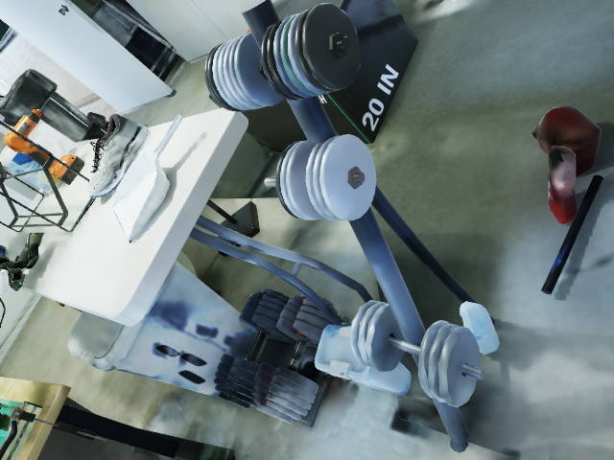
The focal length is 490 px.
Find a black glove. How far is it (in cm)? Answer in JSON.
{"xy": [30, 259], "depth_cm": 148.7}
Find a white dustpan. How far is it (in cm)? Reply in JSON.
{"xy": [149, 173], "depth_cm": 138.1}
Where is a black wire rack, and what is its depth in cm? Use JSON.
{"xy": [46, 170], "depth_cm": 148.3}
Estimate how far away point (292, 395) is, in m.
1.559
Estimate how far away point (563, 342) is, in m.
1.299
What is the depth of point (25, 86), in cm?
180.0
